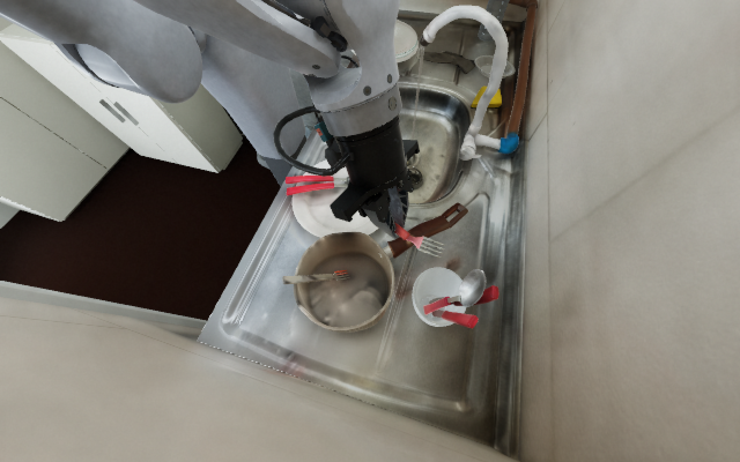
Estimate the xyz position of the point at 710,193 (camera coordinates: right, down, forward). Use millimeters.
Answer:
(267, -29, 200)

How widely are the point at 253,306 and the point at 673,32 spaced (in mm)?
699

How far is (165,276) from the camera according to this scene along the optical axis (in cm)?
153.8

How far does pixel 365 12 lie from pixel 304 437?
31.4 cm

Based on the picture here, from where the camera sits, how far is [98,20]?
270 millimetres

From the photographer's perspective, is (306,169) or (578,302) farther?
(578,302)

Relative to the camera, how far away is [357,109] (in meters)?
0.21

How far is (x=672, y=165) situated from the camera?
23.7cm

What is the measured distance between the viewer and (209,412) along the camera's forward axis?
19.3 centimetres

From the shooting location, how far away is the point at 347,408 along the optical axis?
0.34 metres

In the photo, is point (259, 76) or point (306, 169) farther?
point (259, 76)

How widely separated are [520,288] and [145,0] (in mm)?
571

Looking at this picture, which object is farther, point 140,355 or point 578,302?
point 578,302

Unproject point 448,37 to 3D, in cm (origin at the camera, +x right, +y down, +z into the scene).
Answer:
(27.5, -68.4, 90.1)

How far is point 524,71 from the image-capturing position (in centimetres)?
71.0

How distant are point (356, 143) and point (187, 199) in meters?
2.00

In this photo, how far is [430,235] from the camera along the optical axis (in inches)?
18.32
